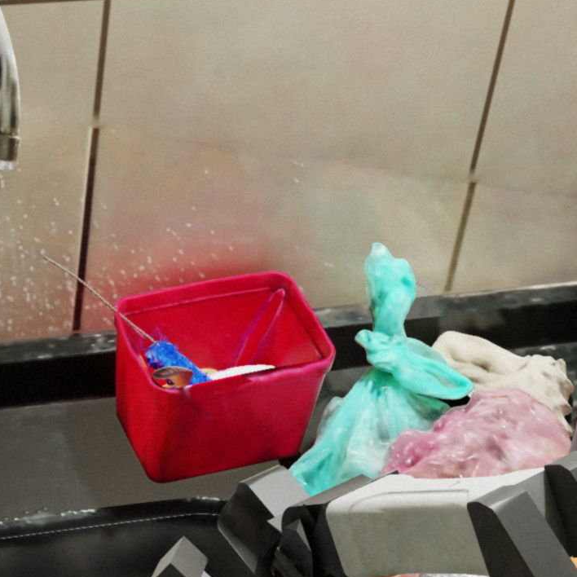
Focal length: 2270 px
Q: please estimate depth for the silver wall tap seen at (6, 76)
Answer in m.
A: 1.48 metres
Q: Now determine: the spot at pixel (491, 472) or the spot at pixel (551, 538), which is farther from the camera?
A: the spot at pixel (491, 472)
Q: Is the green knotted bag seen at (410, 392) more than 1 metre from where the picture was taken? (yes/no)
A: yes
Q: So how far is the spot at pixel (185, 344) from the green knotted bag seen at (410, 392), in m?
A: 0.20 metres
